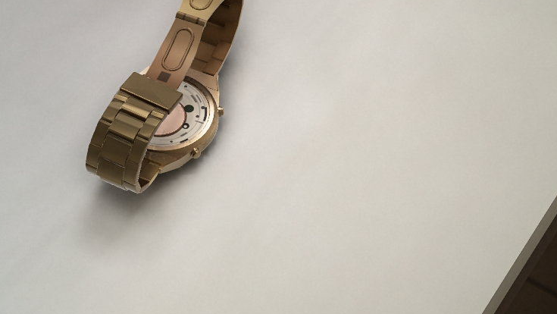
**From this vantage point, how far off is the spot at pixel (x=442, y=151)?**
58.8 centimeters

**How far away from the viewer does the spot at pixel (x=427, y=90) sit?**
60.7 centimeters

**Does the gap between the lens and the gold watch @ (x=136, y=142) exceed 130 centimeters? Answer yes or no.**
no

**Now find how far the gold watch @ (x=136, y=142) is from the spot at pixel (x=427, y=90).**
13.7 centimeters

**Next, the distance between the spot at pixel (x=220, y=81) and the spot at pixel (x=484, y=290).**
14.2 centimeters

**What's the range from the camera to the spot at pixel (x=44, y=221)?**
55.9 centimeters

**What's the distance from my viewpoint to the spot at pixel (x=123, y=14)?**
62.6 centimeters

**Tell me how far into the scene the spot at pixel (x=220, y=81) sits, measured from the camera.**
60.5 centimeters

